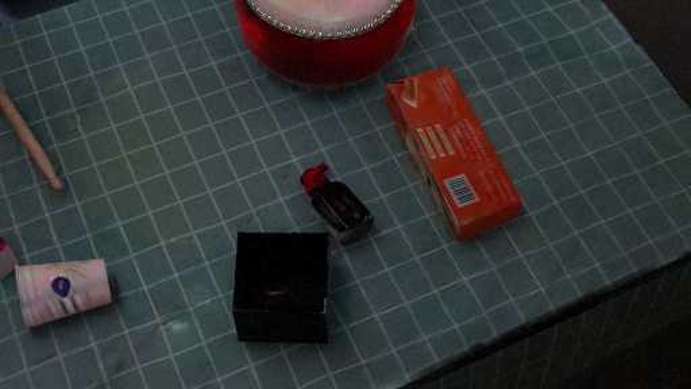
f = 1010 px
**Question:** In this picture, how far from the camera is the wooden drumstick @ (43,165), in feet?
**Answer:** roughly 4.2 feet

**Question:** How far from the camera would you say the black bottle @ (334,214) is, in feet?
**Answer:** roughly 4.0 feet

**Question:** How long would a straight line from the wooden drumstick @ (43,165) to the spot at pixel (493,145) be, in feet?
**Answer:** roughly 1.9 feet

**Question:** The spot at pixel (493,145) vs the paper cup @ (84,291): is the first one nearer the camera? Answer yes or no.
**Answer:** no

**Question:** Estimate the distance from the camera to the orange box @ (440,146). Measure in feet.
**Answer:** roughly 4.1 feet

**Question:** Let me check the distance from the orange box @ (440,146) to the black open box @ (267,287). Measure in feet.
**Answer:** roughly 0.9 feet

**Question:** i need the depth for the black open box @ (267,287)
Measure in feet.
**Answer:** roughly 3.9 feet

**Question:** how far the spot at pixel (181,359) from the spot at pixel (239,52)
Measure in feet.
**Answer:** roughly 1.5 feet

